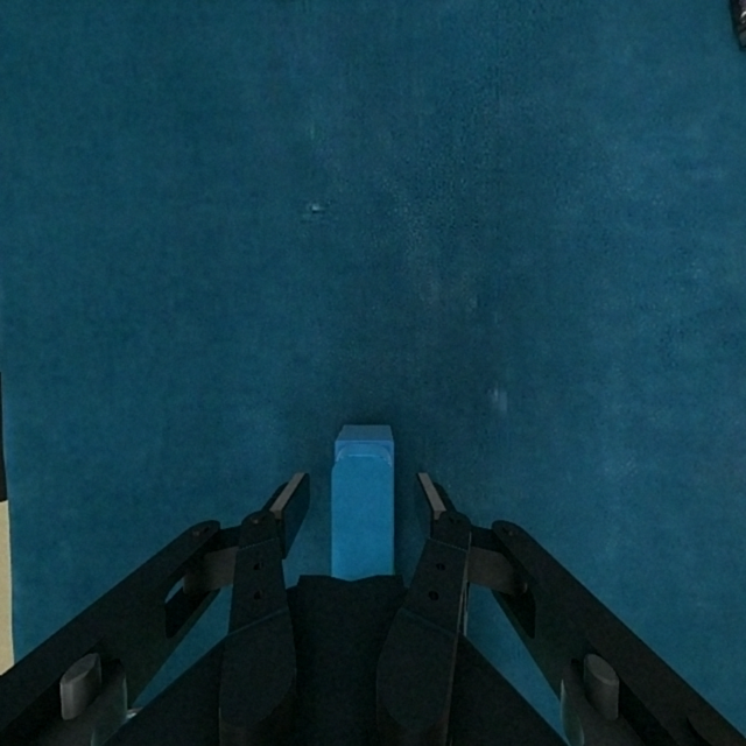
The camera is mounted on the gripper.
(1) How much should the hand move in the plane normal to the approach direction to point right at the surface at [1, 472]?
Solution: left: 336 millimetres, down: 26 millimetres
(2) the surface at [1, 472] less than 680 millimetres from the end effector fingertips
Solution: yep
